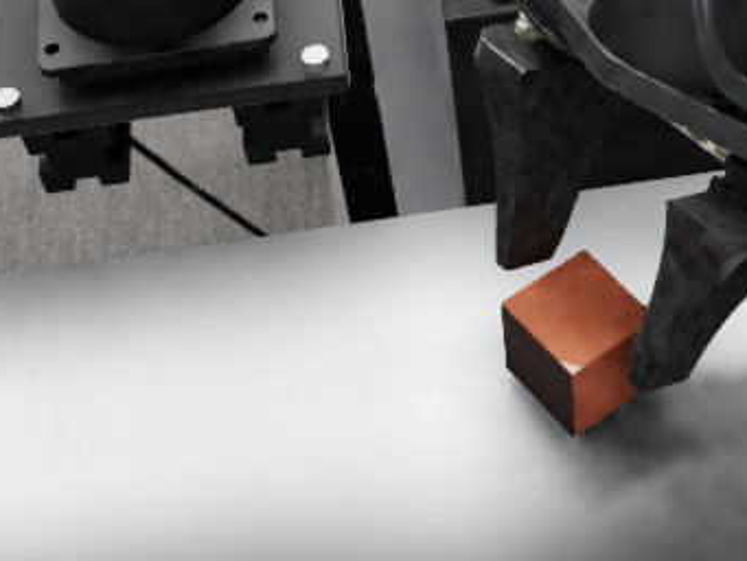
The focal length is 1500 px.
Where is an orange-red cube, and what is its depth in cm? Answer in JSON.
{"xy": [548, 329], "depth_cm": 44.1}
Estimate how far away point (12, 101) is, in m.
0.497
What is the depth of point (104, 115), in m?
0.500
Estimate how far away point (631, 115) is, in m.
0.939
